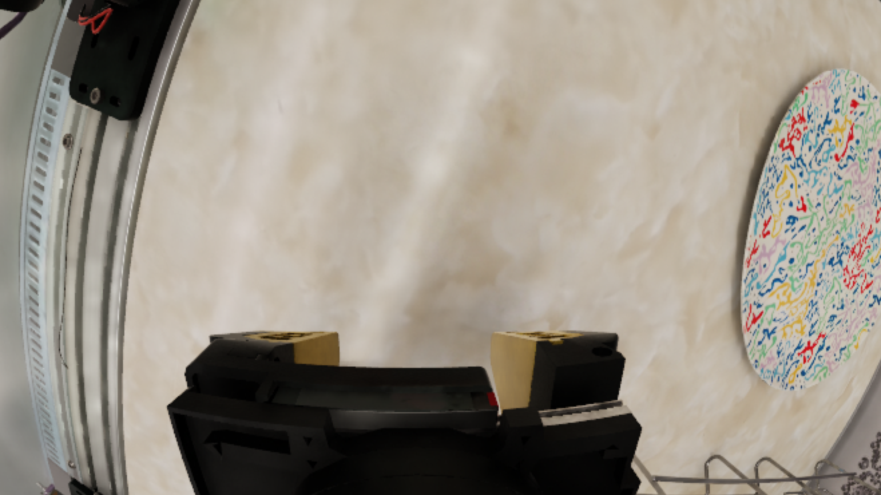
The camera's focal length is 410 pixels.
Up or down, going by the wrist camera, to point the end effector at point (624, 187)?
up
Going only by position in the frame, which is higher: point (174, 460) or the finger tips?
the finger tips
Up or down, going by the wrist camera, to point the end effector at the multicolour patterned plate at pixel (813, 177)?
up
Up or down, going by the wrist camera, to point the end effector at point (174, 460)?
down
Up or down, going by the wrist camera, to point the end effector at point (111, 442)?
down
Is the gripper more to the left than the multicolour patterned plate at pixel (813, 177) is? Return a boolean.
true
